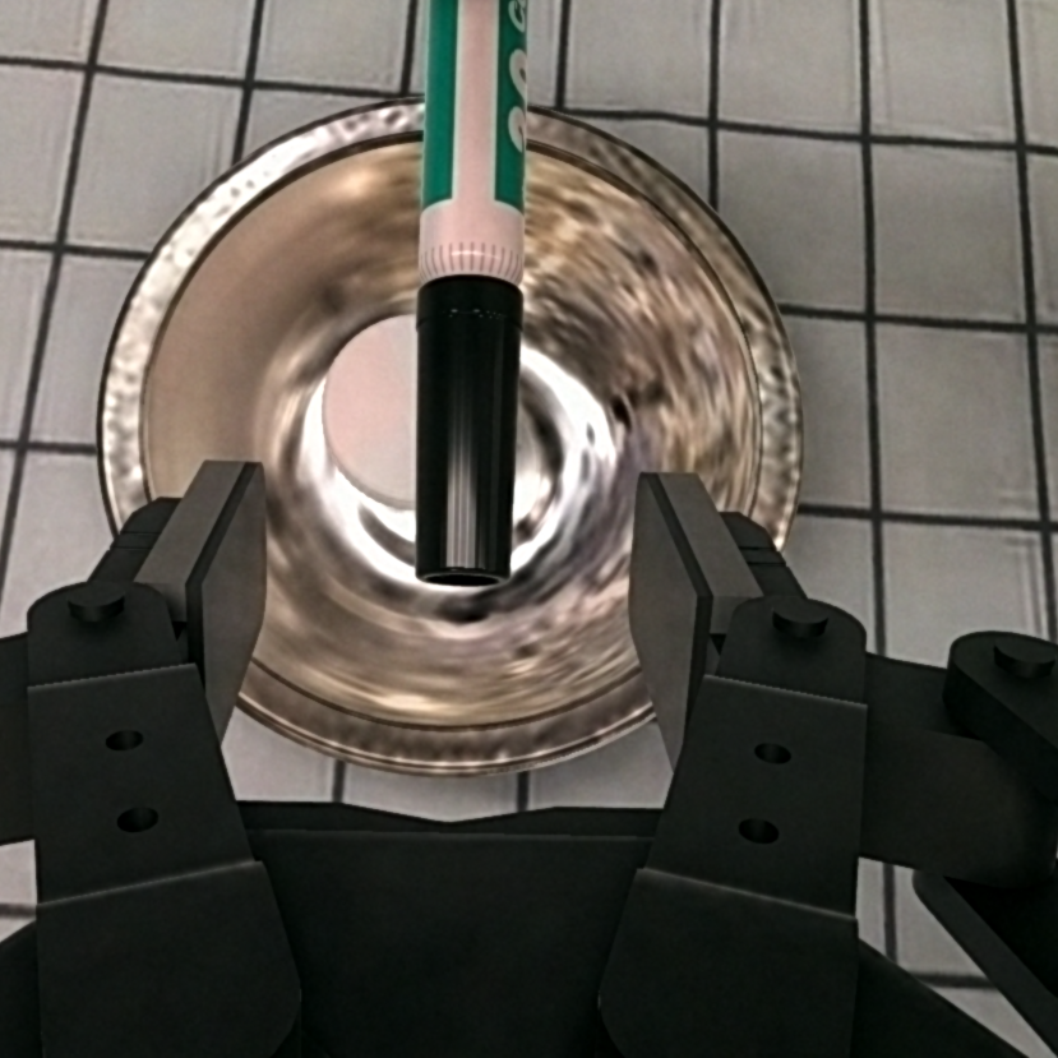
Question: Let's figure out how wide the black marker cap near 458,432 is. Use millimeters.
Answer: 15 millimeters

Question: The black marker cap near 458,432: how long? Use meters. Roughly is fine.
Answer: 0.05 meters

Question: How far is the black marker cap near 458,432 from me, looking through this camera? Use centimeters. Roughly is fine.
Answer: 18 centimeters

